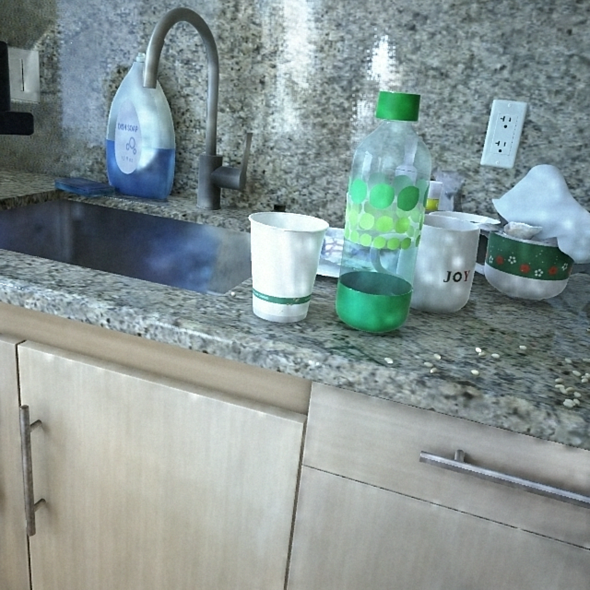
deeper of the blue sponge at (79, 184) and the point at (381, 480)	The blue sponge at (79, 184).
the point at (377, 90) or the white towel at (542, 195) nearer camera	The white towel at (542, 195).
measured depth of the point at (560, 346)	67.4 centimetres.
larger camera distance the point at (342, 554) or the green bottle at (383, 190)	The point at (342, 554).
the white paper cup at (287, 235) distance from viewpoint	61.3 centimetres.
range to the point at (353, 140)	111.9 centimetres.
